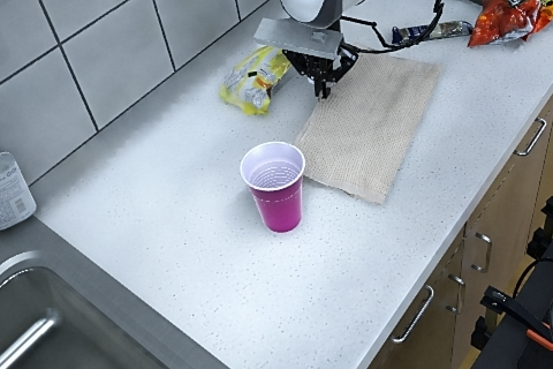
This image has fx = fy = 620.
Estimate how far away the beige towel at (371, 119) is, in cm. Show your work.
Physical size ≈ 17.2 cm
Edges: (318, 95), (412, 138)
Size in pixels = √((412 - 318)² + (138 - 95)²) = 103 px
Depth = focal length × physical size / size in pixels = 620 × 17.2 / 103 = 103.5 cm
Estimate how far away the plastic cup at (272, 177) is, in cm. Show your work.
Physical size ≈ 13.2 cm
Edges: (272, 141), (272, 230)
Size in pixels = 230 - 141 = 89 px
Depth = focal length × physical size / size in pixels = 620 × 13.2 / 89 = 92.0 cm
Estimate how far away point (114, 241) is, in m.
0.953
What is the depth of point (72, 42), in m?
1.037
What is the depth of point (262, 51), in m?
1.174
